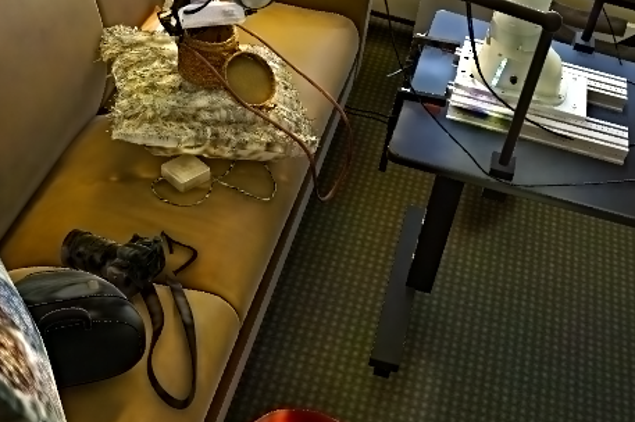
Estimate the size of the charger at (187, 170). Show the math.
Physical size ≈ 8.8 cm
Endpoints: (168, 181), (203, 162)
Size in the image = √((203 - 168)² + (181 - 162)²) = 40 px
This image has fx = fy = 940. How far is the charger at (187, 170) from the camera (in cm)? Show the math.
Depth = focal length · physical size / size in the image = 940 · 8.8 / 40 = 206.8 cm
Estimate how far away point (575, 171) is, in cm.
198.2
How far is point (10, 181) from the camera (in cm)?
190.9
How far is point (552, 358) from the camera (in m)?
2.552
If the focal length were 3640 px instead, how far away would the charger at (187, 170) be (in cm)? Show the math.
Depth = focal length · physical size / size in the image = 3640 · 8.8 / 40 = 800.8 cm
